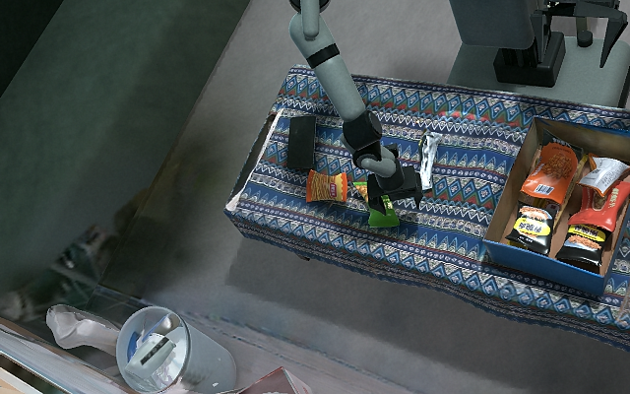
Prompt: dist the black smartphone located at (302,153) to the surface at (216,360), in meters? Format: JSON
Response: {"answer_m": 0.65}

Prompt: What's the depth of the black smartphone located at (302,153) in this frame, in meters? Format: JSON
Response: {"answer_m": 1.69}

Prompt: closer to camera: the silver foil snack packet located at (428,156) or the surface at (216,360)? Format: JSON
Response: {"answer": "silver foil snack packet located at (428,156)"}

